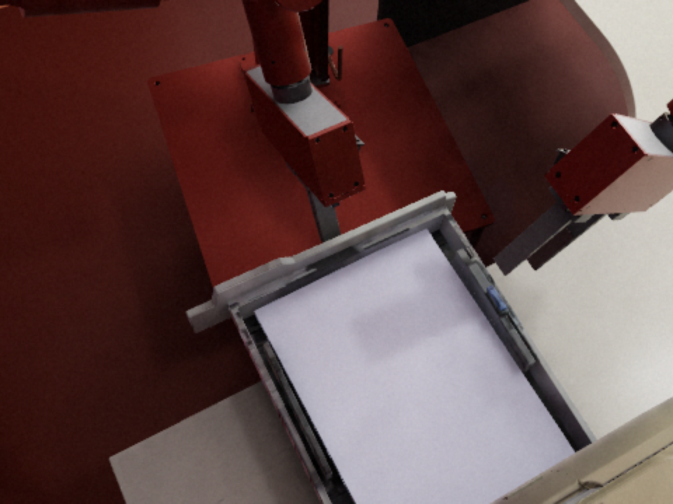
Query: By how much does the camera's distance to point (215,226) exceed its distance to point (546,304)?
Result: 0.58m more distance.
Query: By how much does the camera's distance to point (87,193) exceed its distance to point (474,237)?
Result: 0.24m more distance.
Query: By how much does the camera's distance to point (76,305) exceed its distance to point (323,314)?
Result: 0.83m more distance.
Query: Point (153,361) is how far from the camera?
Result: The camera is 1.53m from point (153,361).
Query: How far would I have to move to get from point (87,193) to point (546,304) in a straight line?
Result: Looks like 1.24m.
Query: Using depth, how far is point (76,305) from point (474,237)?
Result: Approximately 0.88m.
